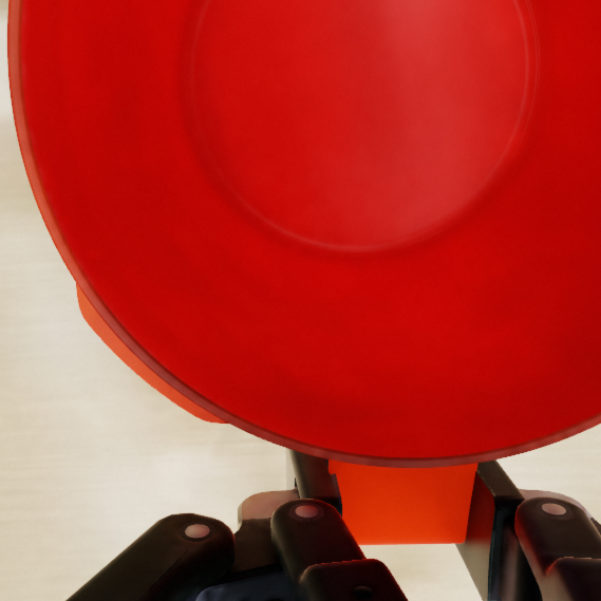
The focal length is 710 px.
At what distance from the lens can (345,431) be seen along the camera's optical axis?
0.140 meters

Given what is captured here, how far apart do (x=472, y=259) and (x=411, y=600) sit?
12.5 centimetres

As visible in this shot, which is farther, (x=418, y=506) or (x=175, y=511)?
(x=175, y=511)

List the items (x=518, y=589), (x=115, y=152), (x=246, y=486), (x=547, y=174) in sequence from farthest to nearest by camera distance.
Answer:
(x=246, y=486), (x=547, y=174), (x=115, y=152), (x=518, y=589)

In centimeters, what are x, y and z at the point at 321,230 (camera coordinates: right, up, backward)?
(0.6, 1.9, -19.9)

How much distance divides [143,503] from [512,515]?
5.08 inches

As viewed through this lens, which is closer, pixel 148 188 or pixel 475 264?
pixel 148 188

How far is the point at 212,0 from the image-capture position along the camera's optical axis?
178 mm

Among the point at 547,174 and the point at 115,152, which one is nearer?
the point at 115,152

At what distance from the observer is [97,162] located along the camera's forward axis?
0.143 meters

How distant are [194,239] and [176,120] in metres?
0.034

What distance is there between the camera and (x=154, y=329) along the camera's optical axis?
0.134 metres

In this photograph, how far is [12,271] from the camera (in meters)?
0.199

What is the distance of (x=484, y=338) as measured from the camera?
168 millimetres

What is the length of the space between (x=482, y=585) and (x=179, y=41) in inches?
5.58

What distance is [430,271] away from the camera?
0.624ft

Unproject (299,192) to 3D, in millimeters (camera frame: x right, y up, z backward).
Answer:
(0, 30, -195)

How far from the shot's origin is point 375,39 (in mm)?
184

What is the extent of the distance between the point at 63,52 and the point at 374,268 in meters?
0.100

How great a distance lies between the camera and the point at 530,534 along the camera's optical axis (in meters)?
0.118

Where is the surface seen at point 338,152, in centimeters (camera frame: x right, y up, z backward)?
(1.0, 4.0, -19.2)

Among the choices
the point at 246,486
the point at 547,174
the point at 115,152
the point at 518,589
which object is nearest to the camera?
the point at 518,589

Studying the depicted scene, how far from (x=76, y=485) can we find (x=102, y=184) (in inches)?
4.56
